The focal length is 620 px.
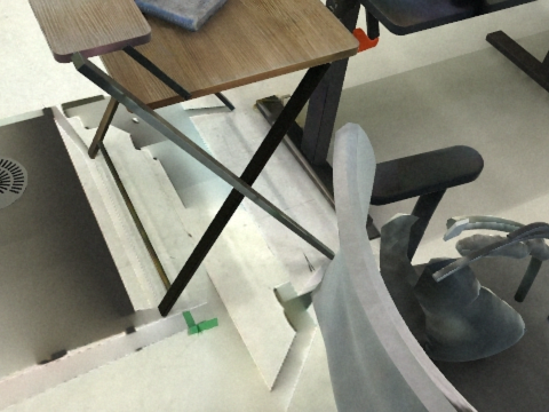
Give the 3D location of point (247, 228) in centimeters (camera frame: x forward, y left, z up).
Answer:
(174.5, 7.6, -6.3)

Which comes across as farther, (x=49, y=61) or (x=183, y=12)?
(x=49, y=61)

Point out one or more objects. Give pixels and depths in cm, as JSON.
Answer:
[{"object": "bag", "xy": [426, 302], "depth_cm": 76.8}]

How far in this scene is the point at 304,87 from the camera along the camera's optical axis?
1177 mm

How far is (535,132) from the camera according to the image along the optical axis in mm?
2119

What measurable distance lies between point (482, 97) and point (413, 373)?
6.337ft

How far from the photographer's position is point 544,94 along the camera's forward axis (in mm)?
2254

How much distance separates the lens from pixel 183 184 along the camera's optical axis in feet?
5.985

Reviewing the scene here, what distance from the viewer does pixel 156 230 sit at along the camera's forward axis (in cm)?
171.0

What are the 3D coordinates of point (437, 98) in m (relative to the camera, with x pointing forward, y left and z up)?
(2.183, -0.568, 0.373)

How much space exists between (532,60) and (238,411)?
66.99 inches

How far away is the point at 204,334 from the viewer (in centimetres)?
152.4

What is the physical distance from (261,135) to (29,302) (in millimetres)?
865

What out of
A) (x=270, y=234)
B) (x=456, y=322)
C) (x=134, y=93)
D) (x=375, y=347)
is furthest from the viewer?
(x=270, y=234)

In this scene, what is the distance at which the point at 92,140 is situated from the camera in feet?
6.248

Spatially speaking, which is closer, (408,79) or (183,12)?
(183,12)

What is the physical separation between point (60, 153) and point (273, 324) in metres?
0.843

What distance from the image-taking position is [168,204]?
1.773 meters
